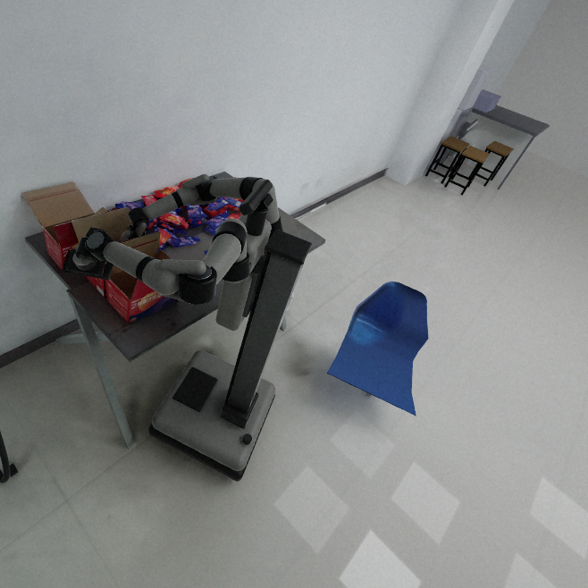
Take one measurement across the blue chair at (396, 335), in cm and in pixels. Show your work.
Actual span ≈ 63.1 cm
Endpoints: (371, 394), (416, 290)
Span in the image = √((416 − 371)² + (394 − 290)²) = 113 px
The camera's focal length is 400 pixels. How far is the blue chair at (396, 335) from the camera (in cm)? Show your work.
Distance from the camera = focal length × actual span / span in the image = 400 × 63.1 / 113 = 223.4 cm
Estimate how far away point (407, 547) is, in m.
1.794
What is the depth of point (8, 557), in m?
1.526
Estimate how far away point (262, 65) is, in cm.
219.7
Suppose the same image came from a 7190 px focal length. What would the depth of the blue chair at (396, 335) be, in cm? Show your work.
Distance from the camera = focal length × actual span / span in the image = 7190 × 63.1 / 113 = 4014.9 cm
